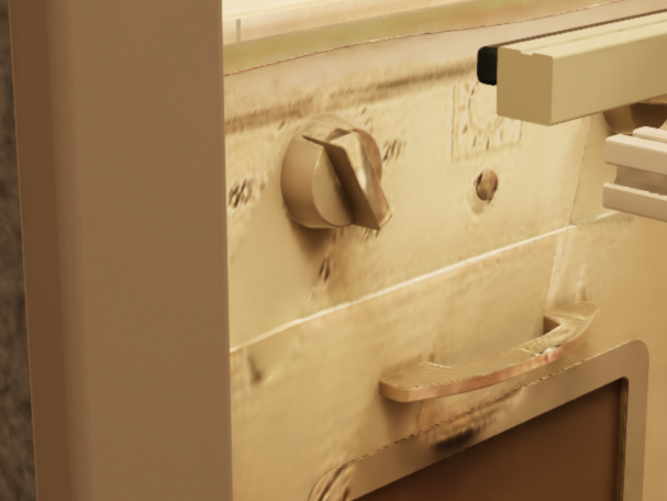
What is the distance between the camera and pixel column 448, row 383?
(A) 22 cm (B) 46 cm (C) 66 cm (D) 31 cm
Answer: (C) 66 cm
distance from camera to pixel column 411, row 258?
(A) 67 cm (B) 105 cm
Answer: (A) 67 cm
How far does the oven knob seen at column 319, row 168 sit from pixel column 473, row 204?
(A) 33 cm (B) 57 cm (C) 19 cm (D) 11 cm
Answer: (D) 11 cm
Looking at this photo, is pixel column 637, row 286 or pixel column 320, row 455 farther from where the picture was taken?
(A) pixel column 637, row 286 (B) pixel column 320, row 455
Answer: (A) pixel column 637, row 286
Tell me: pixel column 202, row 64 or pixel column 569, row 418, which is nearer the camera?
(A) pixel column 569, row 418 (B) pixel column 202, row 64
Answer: (B) pixel column 202, row 64
